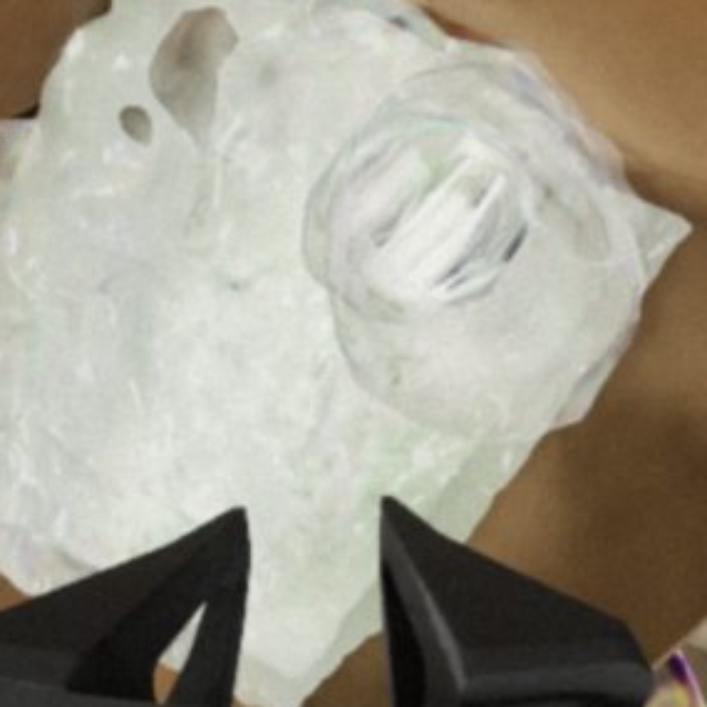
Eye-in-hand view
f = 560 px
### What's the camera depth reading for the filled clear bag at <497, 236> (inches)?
10.6 inches.

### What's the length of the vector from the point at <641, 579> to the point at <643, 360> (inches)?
5.3 inches.

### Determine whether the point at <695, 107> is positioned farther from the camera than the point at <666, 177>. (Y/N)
N.

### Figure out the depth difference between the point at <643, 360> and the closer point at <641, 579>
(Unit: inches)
3.2 inches.

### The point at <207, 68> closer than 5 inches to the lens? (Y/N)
N.

